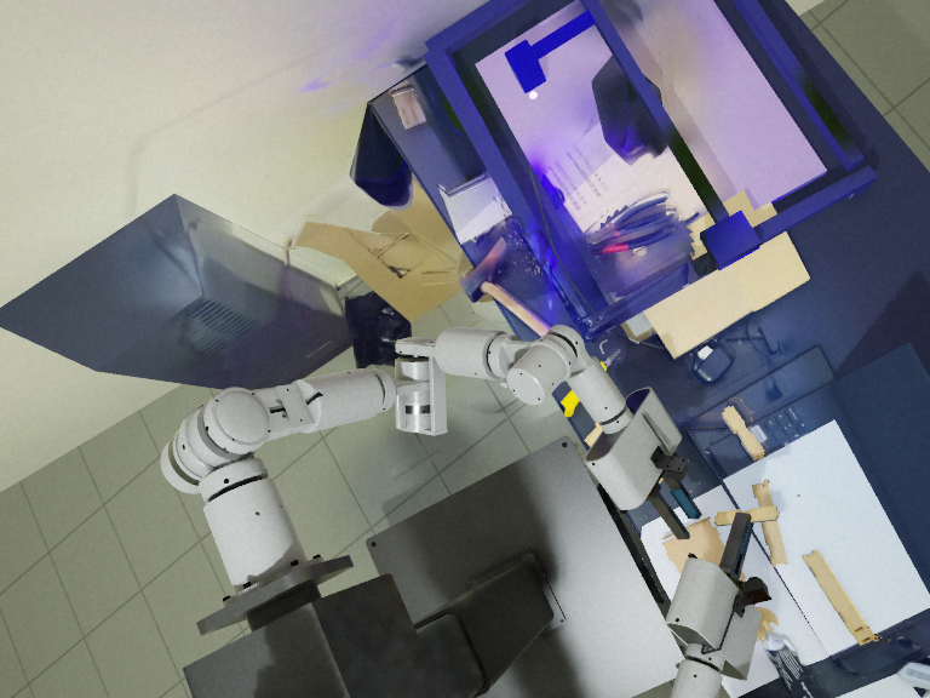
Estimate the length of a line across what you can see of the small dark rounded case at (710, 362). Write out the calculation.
Real size: about 6.2 cm
Edge pixels: (697, 377), (723, 350)
Size in the image = sqrt((723 - 697)^2 + (377 - 350)^2) = 37 px
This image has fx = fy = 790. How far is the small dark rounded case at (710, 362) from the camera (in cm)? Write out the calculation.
Depth = focal length * real size / size in the image = 790 * 6.2 / 37 = 132.4 cm
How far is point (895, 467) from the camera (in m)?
1.14
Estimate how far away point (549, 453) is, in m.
1.85
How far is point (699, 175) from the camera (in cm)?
123.8
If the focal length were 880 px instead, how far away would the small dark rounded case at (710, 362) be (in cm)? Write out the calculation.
Depth = focal length * real size / size in the image = 880 * 6.2 / 37 = 147.5 cm
